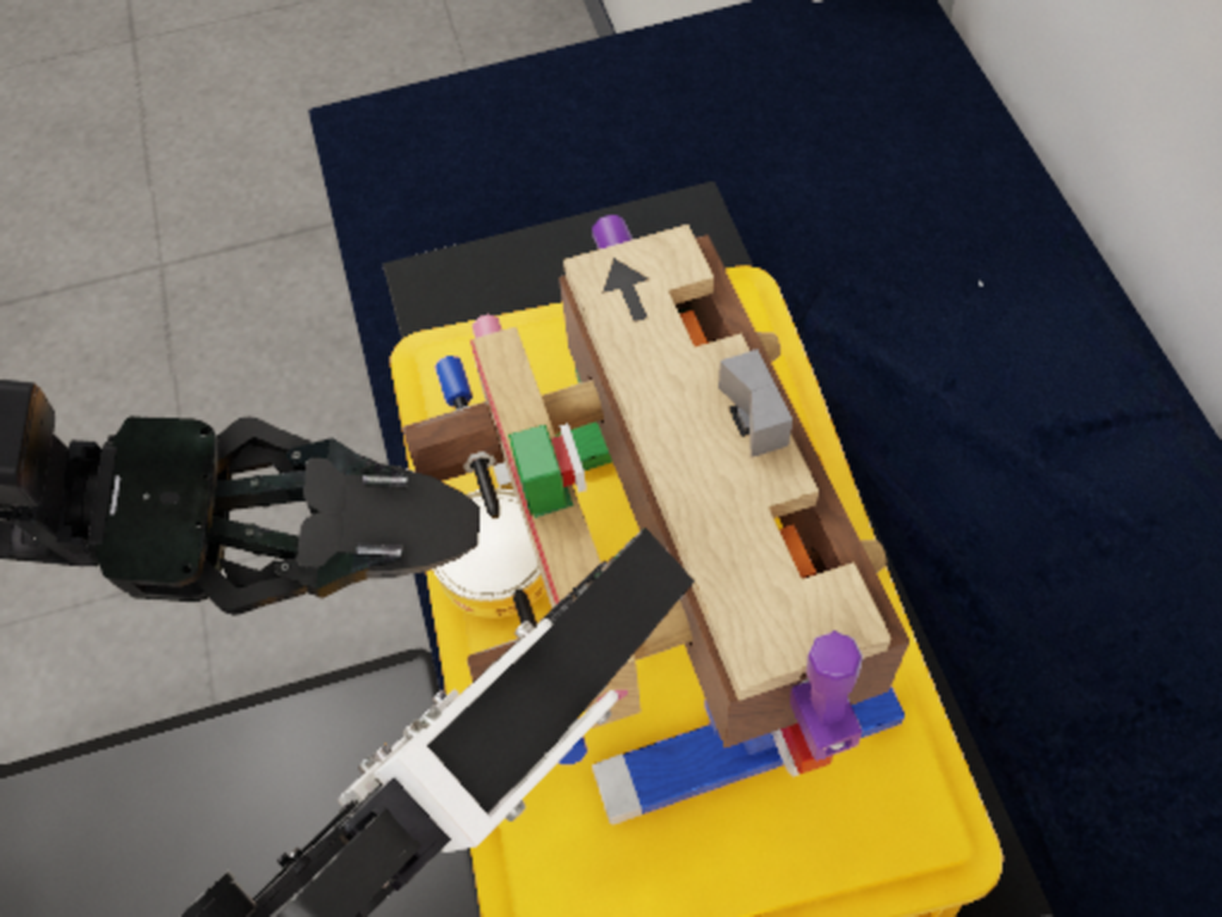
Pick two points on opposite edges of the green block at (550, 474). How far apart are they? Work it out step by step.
Physical span ≈ 4.2 cm
Edge pixels: (537, 426), (560, 506)
Span in pixels = √((560 - 537)² + (506 - 426)²) = 83 px
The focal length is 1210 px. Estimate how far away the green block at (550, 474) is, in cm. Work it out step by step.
Depth = focal length × physical span / span in pixels = 1210 × 4.2 / 83 = 61.2 cm
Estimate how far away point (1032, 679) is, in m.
0.814
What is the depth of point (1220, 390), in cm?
95.7
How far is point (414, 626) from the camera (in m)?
1.680
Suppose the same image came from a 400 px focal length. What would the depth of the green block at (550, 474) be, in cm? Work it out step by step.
Depth = focal length × physical span / span in pixels = 400 × 4.2 / 83 = 20.2 cm
